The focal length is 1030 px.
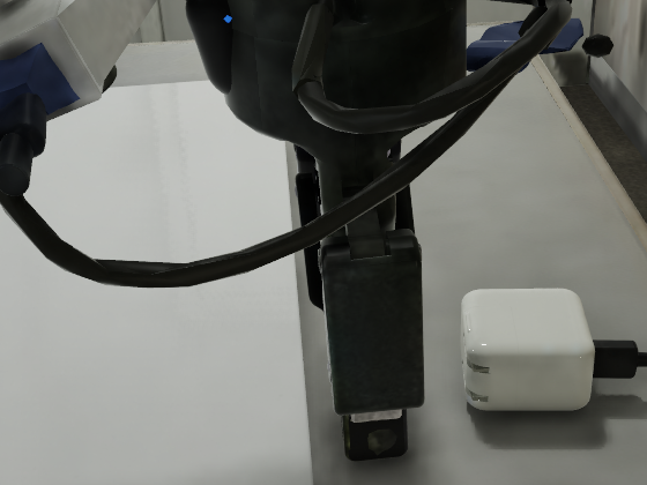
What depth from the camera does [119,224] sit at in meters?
0.501

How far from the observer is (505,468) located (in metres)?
0.347

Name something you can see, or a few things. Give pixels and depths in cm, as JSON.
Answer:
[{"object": "white charger", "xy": [534, 344], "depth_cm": 35.9}]

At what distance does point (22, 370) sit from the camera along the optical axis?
0.399 meters

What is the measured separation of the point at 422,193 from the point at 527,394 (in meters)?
0.182

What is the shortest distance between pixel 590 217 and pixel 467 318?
0.147m

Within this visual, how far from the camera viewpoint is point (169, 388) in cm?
38.4

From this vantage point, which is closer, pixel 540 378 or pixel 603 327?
pixel 540 378

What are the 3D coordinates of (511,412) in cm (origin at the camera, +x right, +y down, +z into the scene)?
(6.8, 6.2, 37.2)

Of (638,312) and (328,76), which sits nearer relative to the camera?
(328,76)

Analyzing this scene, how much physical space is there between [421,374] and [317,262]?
5.0 centimetres

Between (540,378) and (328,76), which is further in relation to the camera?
(540,378)

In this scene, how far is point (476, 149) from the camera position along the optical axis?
570mm

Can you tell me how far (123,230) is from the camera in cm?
49.6

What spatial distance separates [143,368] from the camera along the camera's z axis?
395 mm

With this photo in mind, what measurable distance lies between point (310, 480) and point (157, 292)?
14.0 centimetres

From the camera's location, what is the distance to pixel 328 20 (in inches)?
10.18

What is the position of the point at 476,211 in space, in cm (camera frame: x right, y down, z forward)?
(7.5, -1.5, 50.7)
